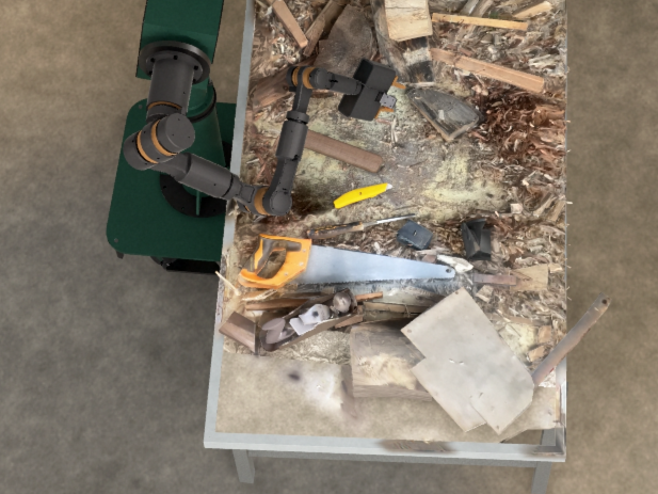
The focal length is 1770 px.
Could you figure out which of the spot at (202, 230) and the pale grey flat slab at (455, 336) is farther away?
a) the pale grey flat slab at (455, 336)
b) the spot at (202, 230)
b
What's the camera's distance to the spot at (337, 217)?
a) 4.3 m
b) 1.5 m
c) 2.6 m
a
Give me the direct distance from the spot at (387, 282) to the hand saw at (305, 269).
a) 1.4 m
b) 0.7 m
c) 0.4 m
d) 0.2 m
d
